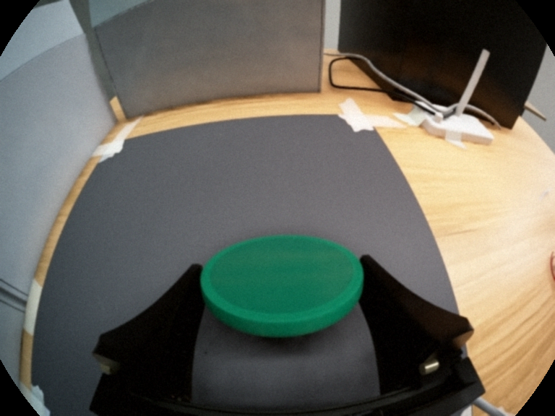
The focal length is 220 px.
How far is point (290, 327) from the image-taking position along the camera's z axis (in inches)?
2.84

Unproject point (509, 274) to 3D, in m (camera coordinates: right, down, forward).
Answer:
(0.230, 0.066, 0.120)

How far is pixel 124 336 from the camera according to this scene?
54mm

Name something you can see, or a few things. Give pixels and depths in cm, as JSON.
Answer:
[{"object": "green lid", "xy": [318, 294], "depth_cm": 8.7}]

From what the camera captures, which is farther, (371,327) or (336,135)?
(336,135)

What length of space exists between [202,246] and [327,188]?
4.57 inches

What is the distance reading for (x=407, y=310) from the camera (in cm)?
6.6

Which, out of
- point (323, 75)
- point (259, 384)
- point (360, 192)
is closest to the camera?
point (259, 384)

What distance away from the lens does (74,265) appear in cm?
14.5

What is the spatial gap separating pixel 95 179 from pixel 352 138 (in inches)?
13.12

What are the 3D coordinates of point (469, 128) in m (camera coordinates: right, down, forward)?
(0.311, -0.129, 0.239)

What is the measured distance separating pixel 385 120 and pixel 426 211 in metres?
0.16

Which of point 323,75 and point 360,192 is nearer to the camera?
point 360,192

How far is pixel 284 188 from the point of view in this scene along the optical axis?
191 millimetres

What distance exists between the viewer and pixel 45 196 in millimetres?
164

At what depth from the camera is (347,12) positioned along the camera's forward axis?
0.39 metres

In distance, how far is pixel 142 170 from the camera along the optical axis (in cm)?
21.8

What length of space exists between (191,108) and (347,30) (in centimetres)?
46.8
